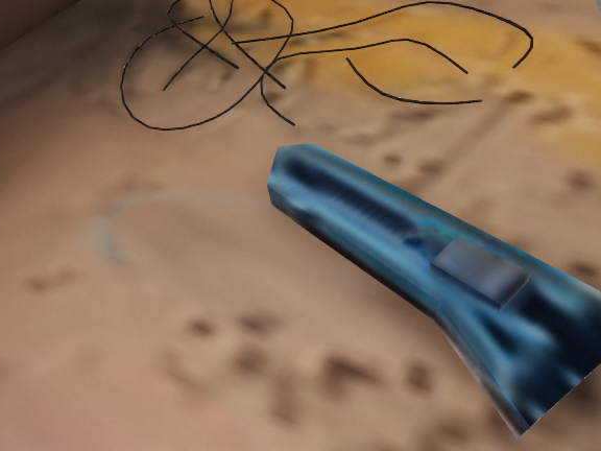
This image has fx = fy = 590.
| the spot at pixel x=342, y=244 depth (from camera) | 19.4 centimetres. |
| the spot at pixel x=509, y=209 depth value | 20.3 centimetres. |
| Euclidean the spot at pixel x=485, y=202–the spot at pixel x=268, y=1 | 20.4 centimetres. |
